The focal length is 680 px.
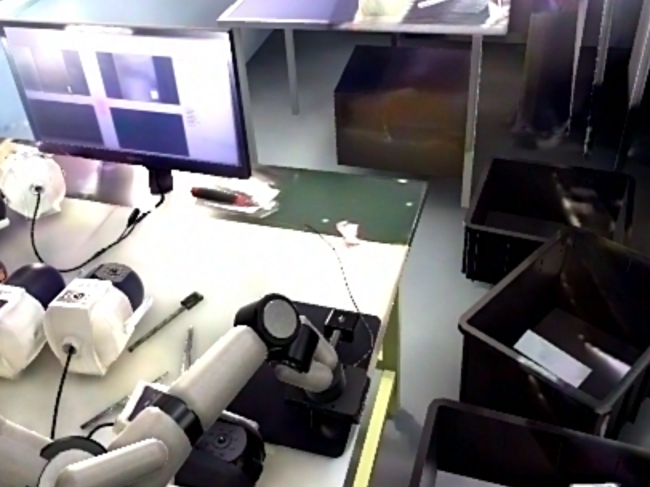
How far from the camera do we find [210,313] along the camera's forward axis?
4.011ft

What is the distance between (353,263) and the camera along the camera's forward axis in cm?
130.6

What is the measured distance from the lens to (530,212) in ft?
8.34

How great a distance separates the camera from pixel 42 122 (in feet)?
4.92

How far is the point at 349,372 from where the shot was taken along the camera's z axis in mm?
942

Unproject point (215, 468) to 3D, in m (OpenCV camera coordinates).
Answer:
(-0.141, 0.286, 0.881)

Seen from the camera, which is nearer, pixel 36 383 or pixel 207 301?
pixel 36 383

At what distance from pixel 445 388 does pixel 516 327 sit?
0.891ft

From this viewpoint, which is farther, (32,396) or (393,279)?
(393,279)

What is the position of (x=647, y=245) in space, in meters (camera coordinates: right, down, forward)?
(1.088, 0.003, 2.414)

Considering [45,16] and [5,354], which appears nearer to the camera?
[5,354]

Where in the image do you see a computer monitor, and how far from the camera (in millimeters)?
(191, 88), 1320 millimeters

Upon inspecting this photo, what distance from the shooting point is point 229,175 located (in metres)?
1.43

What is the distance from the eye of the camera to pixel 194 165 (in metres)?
1.44

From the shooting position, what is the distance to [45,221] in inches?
57.41

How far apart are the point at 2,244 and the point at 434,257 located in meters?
1.47

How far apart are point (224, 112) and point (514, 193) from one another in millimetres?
1477

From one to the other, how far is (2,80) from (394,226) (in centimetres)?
131.1
